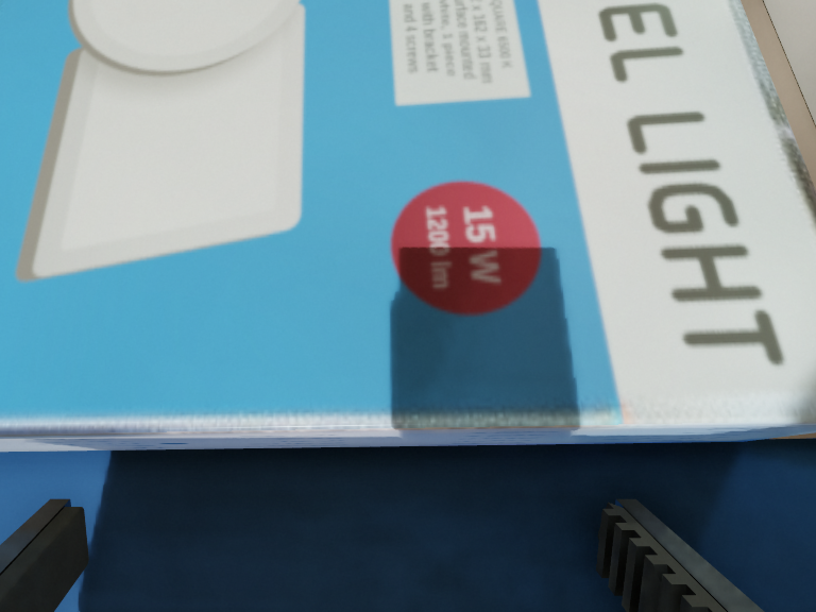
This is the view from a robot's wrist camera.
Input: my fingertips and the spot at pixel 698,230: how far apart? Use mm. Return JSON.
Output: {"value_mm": 84}
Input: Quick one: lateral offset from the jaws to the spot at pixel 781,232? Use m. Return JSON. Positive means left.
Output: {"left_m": -0.077}
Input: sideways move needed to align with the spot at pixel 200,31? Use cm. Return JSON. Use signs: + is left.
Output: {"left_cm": 3.3}
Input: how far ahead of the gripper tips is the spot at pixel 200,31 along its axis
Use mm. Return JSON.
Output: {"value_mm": 46}
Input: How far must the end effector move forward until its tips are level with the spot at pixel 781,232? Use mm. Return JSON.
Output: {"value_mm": 8}
